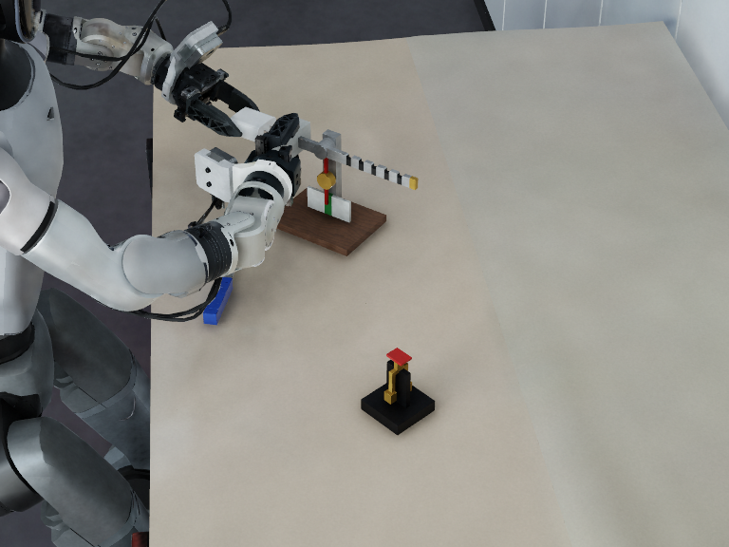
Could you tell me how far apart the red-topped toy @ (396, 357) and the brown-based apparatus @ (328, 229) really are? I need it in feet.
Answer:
approx. 1.1 feet
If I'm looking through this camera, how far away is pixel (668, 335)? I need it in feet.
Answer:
approx. 5.1 feet
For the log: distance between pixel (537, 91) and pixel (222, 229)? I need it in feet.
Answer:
approx. 2.4 feet
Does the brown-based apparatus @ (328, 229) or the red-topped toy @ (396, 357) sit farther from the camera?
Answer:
the brown-based apparatus
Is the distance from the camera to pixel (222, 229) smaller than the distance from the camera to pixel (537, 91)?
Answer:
yes
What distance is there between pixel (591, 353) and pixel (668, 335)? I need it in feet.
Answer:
approx. 0.3 feet
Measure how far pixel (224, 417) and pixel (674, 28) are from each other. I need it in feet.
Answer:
approx. 3.8 feet
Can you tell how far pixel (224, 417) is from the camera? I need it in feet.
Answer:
approx. 4.8 feet
